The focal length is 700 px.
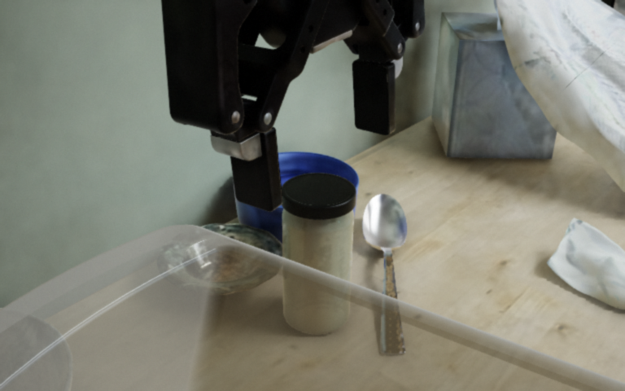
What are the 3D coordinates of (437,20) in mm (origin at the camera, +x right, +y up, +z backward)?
(145, 203, -809)

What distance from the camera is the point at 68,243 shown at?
19.33 inches

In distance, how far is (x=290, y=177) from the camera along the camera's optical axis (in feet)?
2.108

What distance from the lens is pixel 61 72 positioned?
0.445 metres

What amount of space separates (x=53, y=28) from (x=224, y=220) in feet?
0.784

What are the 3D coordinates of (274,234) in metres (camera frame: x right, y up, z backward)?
(-0.030, -0.031, -0.560)

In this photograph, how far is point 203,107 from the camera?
255 mm

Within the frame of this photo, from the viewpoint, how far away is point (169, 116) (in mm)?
529

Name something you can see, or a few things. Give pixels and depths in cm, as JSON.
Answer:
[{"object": "white cloth napkin", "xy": [586, 244], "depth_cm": 54.9}, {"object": "spoon", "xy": [384, 215], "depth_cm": 60.3}]

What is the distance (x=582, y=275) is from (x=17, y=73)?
424 mm

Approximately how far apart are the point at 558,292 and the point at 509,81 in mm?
253

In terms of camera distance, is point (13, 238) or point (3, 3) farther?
point (13, 238)

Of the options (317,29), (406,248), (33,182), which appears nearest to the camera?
(317,29)

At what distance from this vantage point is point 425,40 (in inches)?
31.53

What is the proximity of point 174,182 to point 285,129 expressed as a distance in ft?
0.442

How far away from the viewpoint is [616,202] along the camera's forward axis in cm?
65.9

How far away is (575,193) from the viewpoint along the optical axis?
0.674 metres
